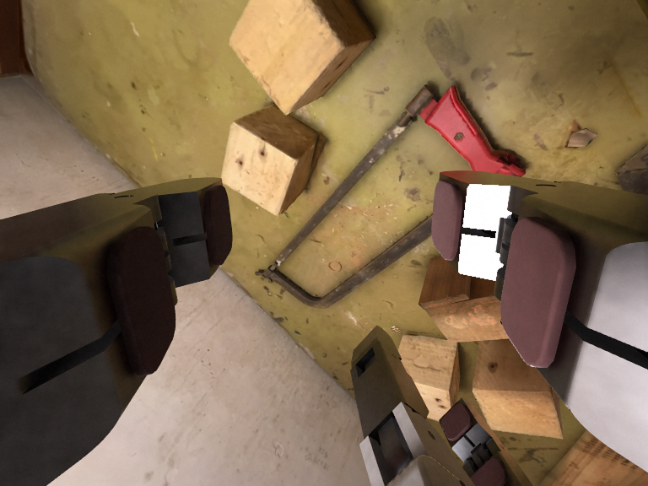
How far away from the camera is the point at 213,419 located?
1.608 feet

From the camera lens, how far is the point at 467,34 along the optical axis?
0.26m

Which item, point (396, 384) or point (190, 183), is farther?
point (396, 384)

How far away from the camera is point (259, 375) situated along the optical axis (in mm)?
563

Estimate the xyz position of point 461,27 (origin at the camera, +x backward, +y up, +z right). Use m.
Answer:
(-0.262, 0.180, 0.114)

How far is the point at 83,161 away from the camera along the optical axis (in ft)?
1.82

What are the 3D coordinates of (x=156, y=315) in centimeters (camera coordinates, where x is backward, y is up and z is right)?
(-7.0, -1.6, -3.7)

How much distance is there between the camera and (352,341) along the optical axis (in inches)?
21.91

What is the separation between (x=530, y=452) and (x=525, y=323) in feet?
2.04

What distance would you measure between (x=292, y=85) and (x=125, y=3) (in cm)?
29.5

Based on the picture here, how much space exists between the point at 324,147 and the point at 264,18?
0.490 ft

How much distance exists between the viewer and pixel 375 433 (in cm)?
18.4

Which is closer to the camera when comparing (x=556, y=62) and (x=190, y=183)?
(x=190, y=183)

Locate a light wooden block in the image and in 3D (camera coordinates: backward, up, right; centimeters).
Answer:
[307,61], at (-25.3, 14.6, -1.3)

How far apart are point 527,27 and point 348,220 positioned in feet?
0.84

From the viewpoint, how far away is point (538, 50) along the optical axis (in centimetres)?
24.9

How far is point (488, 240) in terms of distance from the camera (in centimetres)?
10.8

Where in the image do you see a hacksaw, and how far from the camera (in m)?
(453, 116), 0.278 m

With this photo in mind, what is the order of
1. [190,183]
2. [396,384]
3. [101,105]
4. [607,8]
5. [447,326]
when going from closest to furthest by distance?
[190,183]
[396,384]
[607,8]
[447,326]
[101,105]
